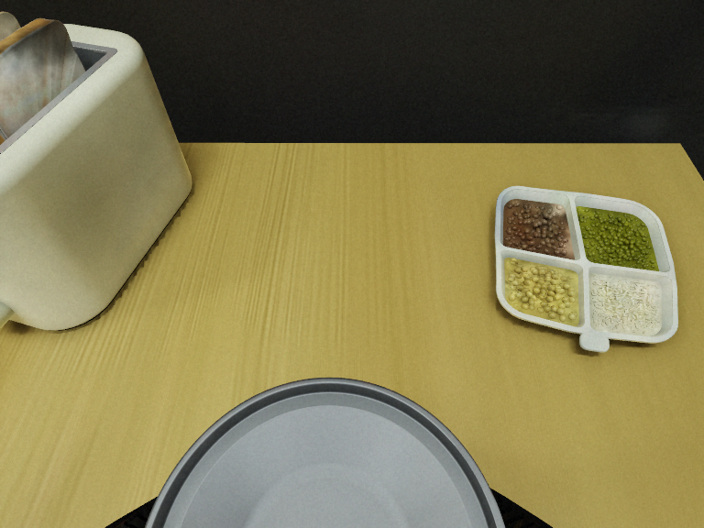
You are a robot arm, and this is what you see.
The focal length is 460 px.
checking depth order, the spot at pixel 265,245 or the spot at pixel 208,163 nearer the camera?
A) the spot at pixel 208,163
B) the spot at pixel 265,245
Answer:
B) the spot at pixel 265,245
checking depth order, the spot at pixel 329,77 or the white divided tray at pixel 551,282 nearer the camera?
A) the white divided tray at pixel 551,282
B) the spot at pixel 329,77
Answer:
A) the white divided tray at pixel 551,282
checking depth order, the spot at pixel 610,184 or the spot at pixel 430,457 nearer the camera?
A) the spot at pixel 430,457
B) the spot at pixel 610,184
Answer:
A) the spot at pixel 430,457
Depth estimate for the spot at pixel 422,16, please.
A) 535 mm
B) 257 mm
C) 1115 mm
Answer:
A) 535 mm
